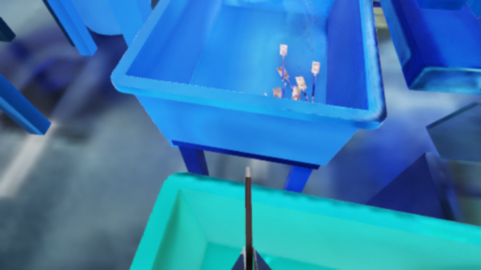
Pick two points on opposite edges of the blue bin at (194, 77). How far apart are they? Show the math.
Actual size: about 29.8 cm
Edges: (112, 82), (383, 82)
Size in the image = 383 - 112 = 271 px
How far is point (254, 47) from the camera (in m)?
0.55
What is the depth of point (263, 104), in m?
0.28
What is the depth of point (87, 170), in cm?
82.3
